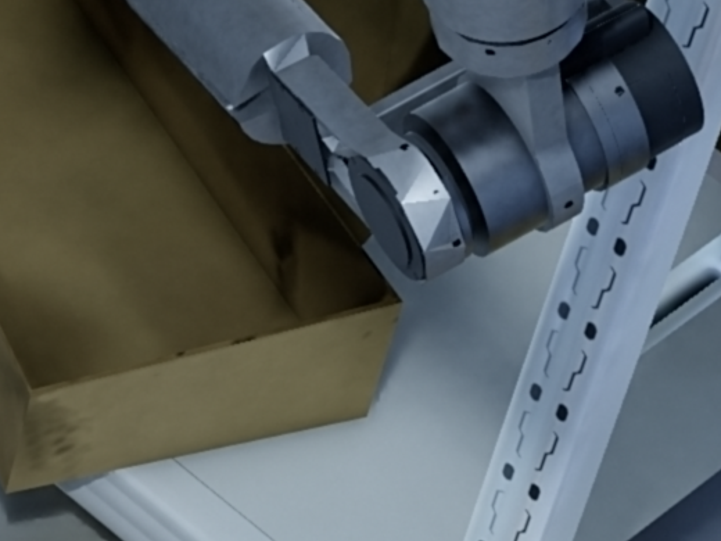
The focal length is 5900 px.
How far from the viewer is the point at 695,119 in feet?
7.577

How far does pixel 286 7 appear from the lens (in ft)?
7.715

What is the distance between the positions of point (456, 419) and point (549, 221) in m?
0.978

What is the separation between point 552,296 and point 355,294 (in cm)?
35.7

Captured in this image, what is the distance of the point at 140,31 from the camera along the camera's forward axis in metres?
3.371

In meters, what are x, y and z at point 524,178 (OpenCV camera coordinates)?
(0.063, -0.036, 2.277)

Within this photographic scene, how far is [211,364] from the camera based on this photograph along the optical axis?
10.351ft

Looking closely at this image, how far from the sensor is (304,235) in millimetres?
3263

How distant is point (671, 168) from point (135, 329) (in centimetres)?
54.8

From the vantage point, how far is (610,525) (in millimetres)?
3240

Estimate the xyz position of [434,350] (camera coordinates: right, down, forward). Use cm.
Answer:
(4.1, 4.5, 330.4)

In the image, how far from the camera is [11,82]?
3.375 metres

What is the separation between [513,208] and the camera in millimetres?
2280

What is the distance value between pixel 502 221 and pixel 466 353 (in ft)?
3.378
